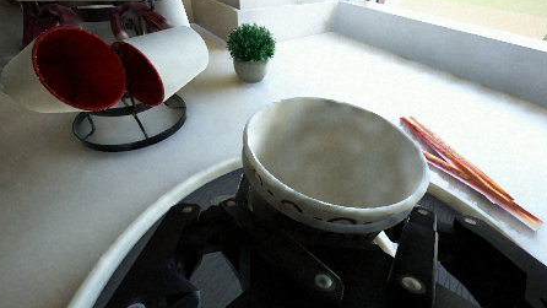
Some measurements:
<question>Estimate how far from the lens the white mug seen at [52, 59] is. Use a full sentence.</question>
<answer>Along the camera's viewing axis, the white mug seen at [52, 59] is 31.3 centimetres out.</answer>
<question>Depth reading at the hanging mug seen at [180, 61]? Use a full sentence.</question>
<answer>Along the camera's viewing axis, the hanging mug seen at [180, 61] is 32.6 centimetres out.</answer>
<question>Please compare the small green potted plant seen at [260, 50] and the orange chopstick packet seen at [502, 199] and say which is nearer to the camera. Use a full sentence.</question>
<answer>Weighing the small green potted plant seen at [260, 50] against the orange chopstick packet seen at [502, 199] for camera distance, the nearer is the orange chopstick packet.</answer>
